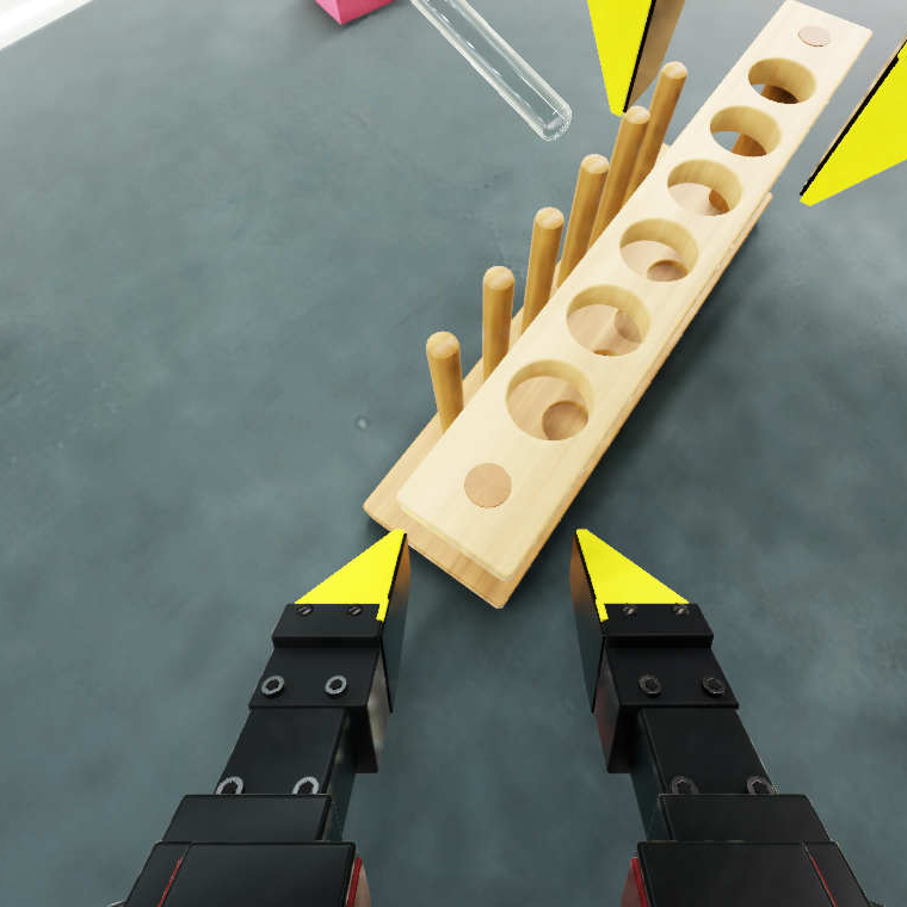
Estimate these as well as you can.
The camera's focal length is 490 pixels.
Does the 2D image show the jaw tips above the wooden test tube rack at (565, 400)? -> No.
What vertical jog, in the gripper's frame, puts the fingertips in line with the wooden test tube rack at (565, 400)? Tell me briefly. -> Jog 2 centimeters up.
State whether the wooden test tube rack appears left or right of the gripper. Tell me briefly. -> It's right for the wooden test tube rack.
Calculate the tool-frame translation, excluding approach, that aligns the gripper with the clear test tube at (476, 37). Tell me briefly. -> The offset is 1 centimeter left and 17 centimeters up.
